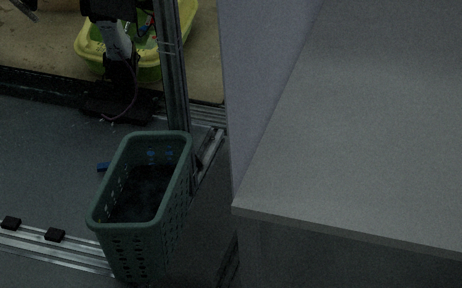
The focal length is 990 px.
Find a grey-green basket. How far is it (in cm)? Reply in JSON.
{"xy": [153, 201], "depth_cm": 221.1}
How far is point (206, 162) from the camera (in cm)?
250.0
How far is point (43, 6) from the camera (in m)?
3.020
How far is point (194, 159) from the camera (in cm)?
236.7
